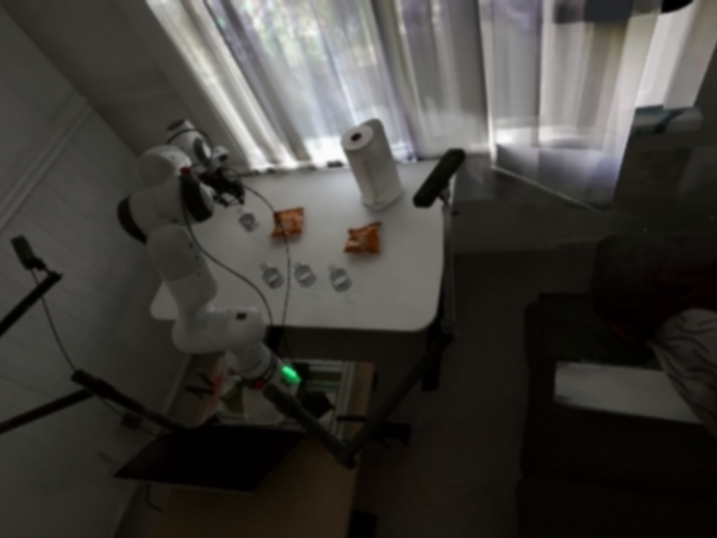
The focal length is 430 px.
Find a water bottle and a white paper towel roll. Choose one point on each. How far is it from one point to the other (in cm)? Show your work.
Water bottle: at (342, 286), depth ~ 138.7 cm
White paper towel roll: at (365, 138), depth ~ 149.0 cm
Difference in the image plane ~ 52.6 cm
Depth difference = 149.0 - 138.7 = 10.3 cm
Total distance = sqrt(difference in the image plane**2 + depth difference**2) = sqrt(52.6**2 + 10.3**2) = 53.6 cm
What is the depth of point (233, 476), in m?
1.206
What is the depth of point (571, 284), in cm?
211.9
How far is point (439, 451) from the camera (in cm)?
188.6
